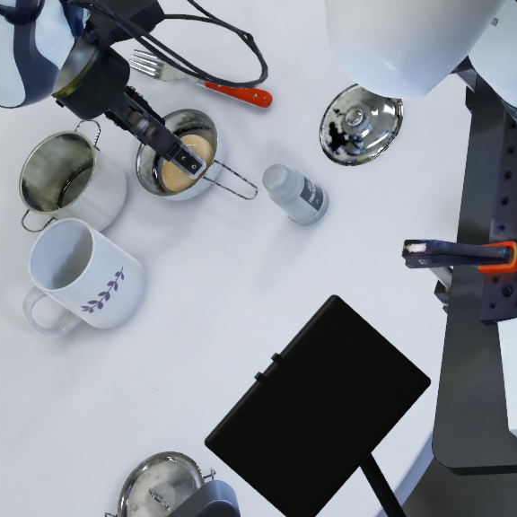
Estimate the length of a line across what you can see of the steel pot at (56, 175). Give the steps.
Physical span ≈ 11.0 cm
Edges: (19, 176), (124, 174)
Span in pixels = √((124 - 19)² + (176 - 174)²) = 105 px
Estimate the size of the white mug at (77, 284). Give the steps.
Physical span ≈ 12.4 cm
Edges: (41, 334), (110, 241)
Span in pixels = √((110 - 41)² + (334 - 241)²) = 116 px
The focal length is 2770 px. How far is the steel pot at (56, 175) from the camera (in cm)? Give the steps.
Distance from the camera = focal length × physical span / span in pixels = 2770 × 11.0 / 105 = 290.2 cm
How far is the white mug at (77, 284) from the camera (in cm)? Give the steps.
Distance from the camera = focal length × physical span / span in pixels = 2770 × 12.4 / 116 = 296.1 cm
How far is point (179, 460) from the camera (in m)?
2.666
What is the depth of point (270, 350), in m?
2.712
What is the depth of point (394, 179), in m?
2.714
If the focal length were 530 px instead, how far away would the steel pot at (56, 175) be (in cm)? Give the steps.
Distance from the camera = focal length × physical span / span in pixels = 530 × 11.0 / 105 = 55.5 cm
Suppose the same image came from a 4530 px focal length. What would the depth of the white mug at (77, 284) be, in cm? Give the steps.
Distance from the camera = focal length × physical span / span in pixels = 4530 × 12.4 / 116 = 484.2 cm
